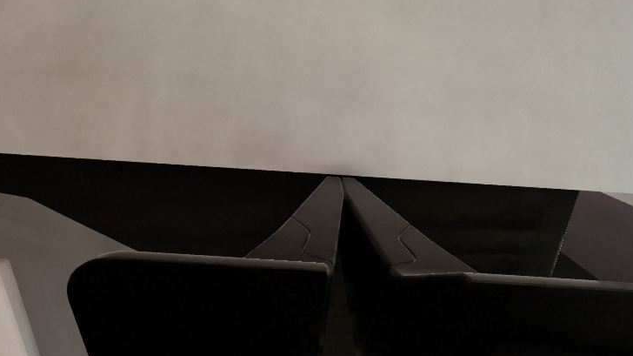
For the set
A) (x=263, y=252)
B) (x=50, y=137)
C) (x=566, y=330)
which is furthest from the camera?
(x=50, y=137)

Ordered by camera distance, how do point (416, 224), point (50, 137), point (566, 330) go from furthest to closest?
point (416, 224) → point (50, 137) → point (566, 330)

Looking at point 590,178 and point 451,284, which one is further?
point 590,178

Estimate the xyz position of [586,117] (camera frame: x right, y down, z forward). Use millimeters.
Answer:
(86, -19, 115)

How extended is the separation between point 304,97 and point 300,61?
0.011 metres

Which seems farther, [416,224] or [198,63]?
[416,224]

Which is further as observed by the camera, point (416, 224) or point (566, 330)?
point (416, 224)

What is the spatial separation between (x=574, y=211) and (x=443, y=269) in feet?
1.052

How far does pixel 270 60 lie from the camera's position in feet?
0.357

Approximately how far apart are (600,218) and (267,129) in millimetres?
317

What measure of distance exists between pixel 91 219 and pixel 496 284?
0.155m

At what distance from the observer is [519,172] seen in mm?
113

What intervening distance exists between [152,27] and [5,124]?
5.1cm

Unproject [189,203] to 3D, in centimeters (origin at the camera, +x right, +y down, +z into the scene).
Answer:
(-5.2, 1.0, 14.5)

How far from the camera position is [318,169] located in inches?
4.30

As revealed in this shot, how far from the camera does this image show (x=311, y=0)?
110 mm

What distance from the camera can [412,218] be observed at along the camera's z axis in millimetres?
152

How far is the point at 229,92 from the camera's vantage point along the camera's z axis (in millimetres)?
108

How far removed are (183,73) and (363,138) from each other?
58 mm

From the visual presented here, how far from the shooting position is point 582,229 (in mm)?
275

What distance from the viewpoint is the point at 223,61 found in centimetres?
10.8

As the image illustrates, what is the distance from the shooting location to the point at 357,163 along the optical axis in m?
0.110

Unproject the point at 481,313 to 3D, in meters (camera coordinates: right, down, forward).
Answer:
(0.018, 0.015, 0.040)
